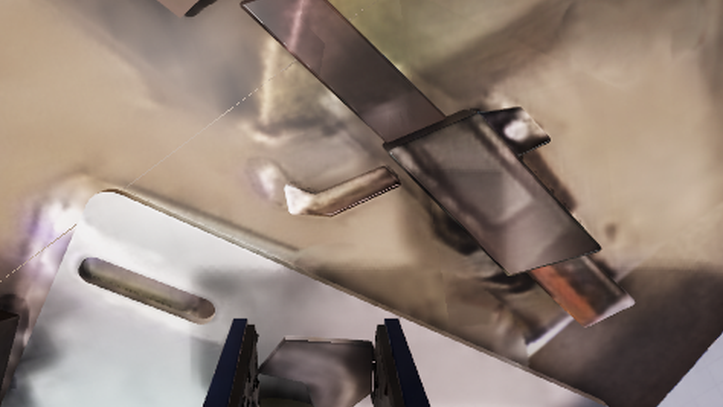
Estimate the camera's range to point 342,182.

5.6 inches

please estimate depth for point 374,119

5.4 inches

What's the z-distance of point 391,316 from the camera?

6.2 inches

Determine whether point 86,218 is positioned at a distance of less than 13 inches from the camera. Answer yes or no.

Yes

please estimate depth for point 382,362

4.3 inches

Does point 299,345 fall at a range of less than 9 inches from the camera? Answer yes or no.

Yes

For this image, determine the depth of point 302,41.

5.0 inches

